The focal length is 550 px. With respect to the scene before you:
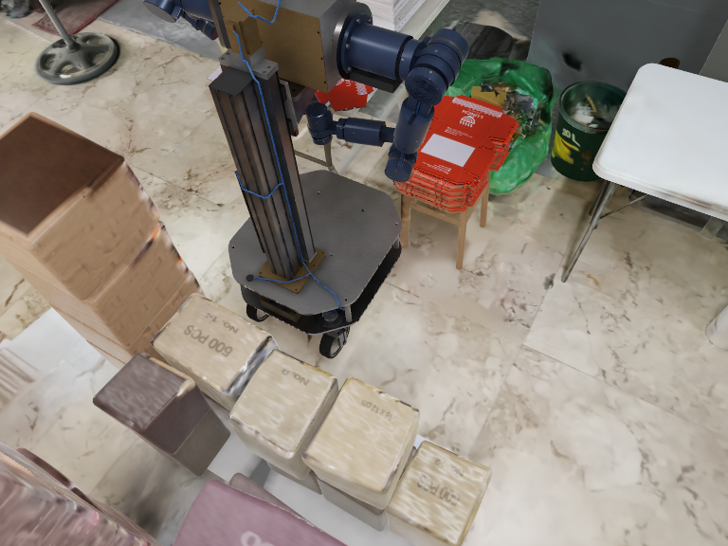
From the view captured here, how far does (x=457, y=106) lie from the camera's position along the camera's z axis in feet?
6.80

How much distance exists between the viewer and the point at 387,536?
5.986 ft

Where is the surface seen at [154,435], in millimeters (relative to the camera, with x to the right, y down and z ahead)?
(-589, 458, 1561)

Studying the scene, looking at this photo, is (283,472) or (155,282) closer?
(155,282)

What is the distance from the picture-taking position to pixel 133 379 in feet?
5.25

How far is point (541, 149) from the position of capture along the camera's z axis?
8.383 feet

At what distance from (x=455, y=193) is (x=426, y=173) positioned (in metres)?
0.12

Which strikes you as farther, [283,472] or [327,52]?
[283,472]

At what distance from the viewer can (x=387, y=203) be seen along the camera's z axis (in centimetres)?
208.2

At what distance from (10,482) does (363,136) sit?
1144 millimetres

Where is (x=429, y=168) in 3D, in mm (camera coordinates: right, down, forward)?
(227, -361, 1907)

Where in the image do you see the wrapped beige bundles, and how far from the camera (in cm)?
(438, 518), 152.7 cm

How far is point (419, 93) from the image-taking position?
1.26m

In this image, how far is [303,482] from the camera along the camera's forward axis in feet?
6.05

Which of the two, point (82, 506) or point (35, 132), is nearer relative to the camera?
point (82, 506)

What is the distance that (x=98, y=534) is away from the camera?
1.20 meters

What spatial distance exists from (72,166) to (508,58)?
2.38 meters

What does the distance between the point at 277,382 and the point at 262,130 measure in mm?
667
